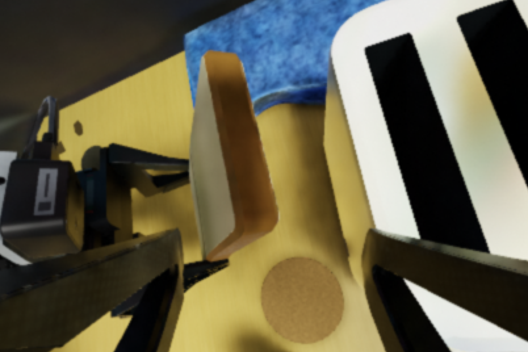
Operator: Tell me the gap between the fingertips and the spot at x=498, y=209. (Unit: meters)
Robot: about 0.127 meters
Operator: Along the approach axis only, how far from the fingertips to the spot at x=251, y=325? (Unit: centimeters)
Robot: about 15.8 centimeters
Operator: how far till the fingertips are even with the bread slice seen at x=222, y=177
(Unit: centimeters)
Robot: about 3.7 centimeters
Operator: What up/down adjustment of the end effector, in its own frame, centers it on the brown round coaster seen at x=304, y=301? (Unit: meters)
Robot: down: 0.182 meters
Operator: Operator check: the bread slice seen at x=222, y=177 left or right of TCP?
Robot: left
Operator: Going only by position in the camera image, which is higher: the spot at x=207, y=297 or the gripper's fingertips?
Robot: the gripper's fingertips
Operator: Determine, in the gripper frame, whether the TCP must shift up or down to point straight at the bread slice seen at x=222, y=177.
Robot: up
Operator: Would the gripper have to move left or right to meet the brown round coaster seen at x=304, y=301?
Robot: right
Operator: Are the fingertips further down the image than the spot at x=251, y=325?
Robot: no
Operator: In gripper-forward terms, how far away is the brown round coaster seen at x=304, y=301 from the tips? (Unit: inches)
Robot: about 6.2 inches
